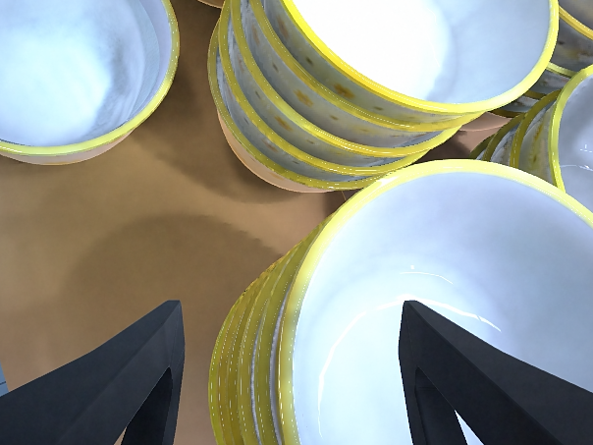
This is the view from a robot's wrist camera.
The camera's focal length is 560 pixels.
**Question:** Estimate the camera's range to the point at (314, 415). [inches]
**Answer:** 7.1 in

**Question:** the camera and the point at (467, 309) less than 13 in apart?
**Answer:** yes

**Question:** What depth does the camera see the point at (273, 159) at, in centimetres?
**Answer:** 27.0 cm

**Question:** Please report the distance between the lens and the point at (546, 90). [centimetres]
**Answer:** 29.6 cm

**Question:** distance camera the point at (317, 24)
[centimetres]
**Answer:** 25.2 cm

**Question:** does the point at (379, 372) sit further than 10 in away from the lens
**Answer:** no

